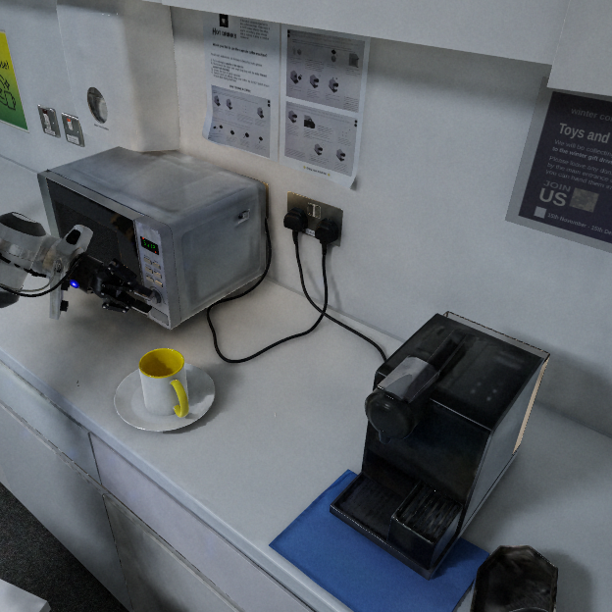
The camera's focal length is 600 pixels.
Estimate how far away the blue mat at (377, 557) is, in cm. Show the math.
Actual size ≈ 24.6 cm
Edges: (304, 510), (455, 607)
Size in pixels = √((455 - 304)² + (607 - 510)²) = 179 px
Depth = focal length × actual size / size in pixels = 600 × 24.6 / 179 = 82.5 cm
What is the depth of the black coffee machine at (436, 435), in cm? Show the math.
Actual size ≈ 36.3 cm
Edges: (388, 552), (482, 325)
Size in pixels = √((482 - 388)² + (552 - 325)²) = 246 px
Depth = focal length × actual size / size in pixels = 600 × 36.3 / 246 = 88.5 cm
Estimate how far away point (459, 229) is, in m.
1.07
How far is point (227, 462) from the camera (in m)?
1.02
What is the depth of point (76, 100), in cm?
144.4
